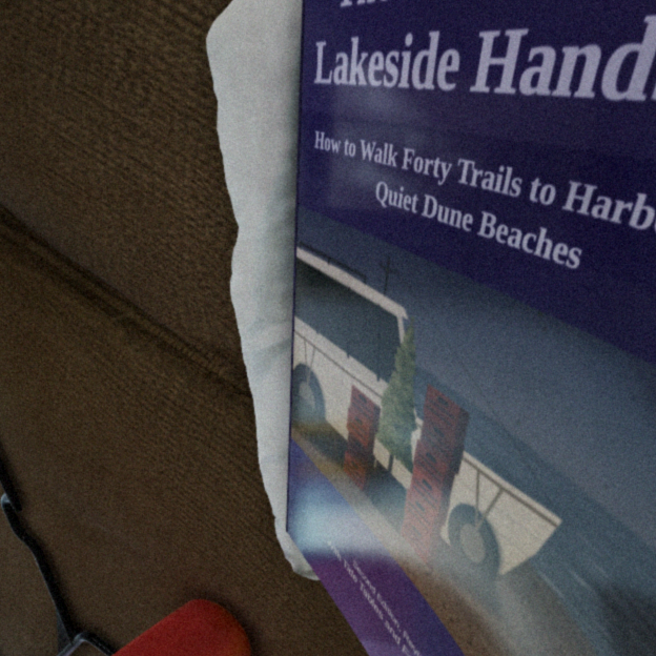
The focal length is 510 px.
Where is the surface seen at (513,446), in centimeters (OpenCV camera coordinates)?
(3.9, 2.5, 10.0)

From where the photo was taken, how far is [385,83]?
12.9cm

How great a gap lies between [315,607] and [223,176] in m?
0.215

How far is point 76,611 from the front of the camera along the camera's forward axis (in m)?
0.417

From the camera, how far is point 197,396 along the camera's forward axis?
279 mm

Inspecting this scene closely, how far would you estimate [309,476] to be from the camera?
0.198 m

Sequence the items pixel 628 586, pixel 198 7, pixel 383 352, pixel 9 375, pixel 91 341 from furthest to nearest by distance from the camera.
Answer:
1. pixel 9 375
2. pixel 91 341
3. pixel 198 7
4. pixel 383 352
5. pixel 628 586

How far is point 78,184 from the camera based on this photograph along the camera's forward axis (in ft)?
0.898

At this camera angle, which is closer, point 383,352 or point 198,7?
point 383,352

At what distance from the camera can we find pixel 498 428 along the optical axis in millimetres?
104

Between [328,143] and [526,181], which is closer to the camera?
[526,181]

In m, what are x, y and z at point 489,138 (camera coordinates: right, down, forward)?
(0.032, -0.036, 0.101)

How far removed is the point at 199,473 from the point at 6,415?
16.9 centimetres

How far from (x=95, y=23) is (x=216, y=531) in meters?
0.239

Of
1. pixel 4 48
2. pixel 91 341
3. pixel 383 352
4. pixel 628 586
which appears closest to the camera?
pixel 628 586

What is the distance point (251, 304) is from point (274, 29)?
0.287ft

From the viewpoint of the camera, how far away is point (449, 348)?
11.7cm

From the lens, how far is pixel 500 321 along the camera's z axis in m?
0.101

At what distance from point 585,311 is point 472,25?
0.197 feet

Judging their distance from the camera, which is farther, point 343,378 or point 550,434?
point 343,378

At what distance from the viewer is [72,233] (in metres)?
0.305

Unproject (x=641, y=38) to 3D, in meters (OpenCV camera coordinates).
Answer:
(0.045, -0.041, 0.073)

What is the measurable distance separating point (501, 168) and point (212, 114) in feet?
0.490
